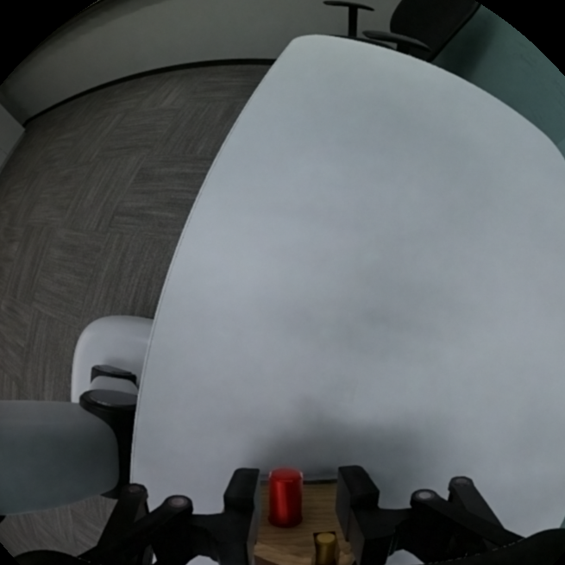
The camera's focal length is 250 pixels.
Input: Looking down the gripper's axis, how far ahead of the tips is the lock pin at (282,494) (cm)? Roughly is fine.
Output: 3 cm
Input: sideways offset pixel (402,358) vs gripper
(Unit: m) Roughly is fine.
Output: right by 0.08 m
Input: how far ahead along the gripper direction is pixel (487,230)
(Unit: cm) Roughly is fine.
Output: 9 cm
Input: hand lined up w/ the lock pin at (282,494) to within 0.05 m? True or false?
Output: true
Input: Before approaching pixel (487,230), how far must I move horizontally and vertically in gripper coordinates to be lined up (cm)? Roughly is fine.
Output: right by 19 cm, up by 15 cm
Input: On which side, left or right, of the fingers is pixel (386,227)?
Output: right
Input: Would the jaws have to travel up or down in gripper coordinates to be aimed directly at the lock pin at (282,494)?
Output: down
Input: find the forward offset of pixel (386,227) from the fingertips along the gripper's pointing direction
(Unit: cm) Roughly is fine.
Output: 9 cm
